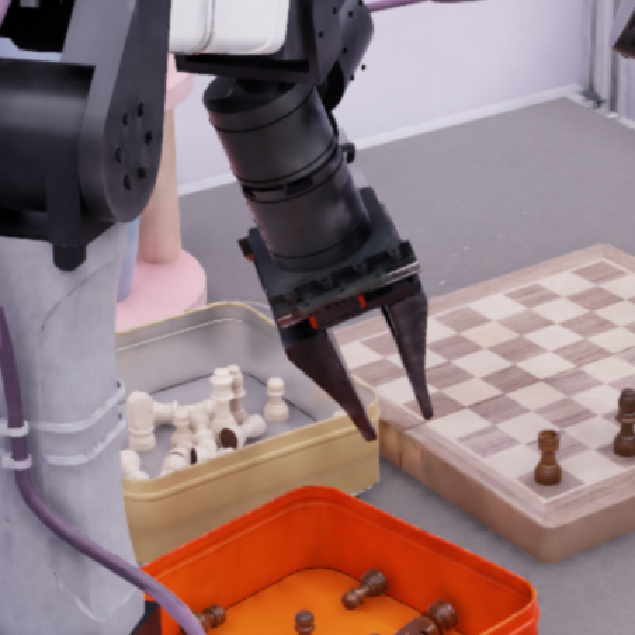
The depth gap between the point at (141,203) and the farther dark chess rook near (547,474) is 0.45 m.
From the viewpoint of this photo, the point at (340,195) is 1.28 m away.
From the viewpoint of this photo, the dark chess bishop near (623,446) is 1.49 m away.
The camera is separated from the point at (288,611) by 1.39 m.
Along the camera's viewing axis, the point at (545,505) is 1.44 m out.
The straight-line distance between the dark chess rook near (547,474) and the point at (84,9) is 0.57 m.
